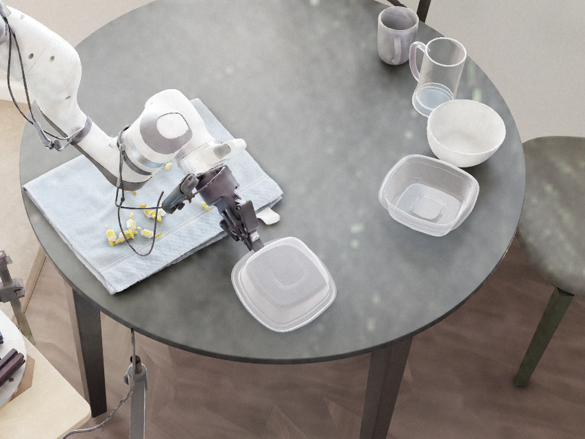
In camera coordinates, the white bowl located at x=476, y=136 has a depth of 7.6 ft.
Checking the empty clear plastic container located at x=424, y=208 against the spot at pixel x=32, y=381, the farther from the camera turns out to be the empty clear plastic container located at x=424, y=208.
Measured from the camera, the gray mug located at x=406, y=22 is 8.0 ft away.
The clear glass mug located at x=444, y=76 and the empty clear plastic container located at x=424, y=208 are 1.0 ft apart.
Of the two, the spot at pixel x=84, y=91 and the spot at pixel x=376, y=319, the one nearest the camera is the spot at pixel x=376, y=319.
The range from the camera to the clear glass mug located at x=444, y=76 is 7.4 ft.
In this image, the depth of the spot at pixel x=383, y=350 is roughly 7.1 ft.
